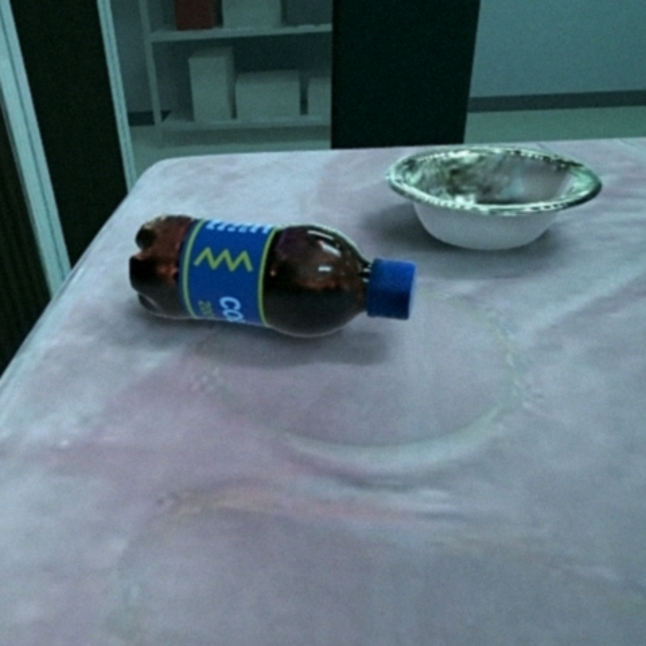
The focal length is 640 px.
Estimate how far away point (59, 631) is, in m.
0.20
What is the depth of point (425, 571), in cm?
21.3
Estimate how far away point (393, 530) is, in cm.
22.8
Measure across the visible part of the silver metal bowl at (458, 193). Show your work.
Actual size ≈ 10.8 cm
Opposite edges: (403, 197), (594, 197)
Size in the image = 594 - 403 = 191 px
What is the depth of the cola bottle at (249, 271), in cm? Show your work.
Actual size ≈ 12.1 cm
Opposite edges: (133, 255), (367, 288)
Size in the image = √((367 - 133)² + (288 - 255)²) = 236 px
Distance = focal length · actual size / size in the image = 640 · 12.1 / 236 = 32.8 cm
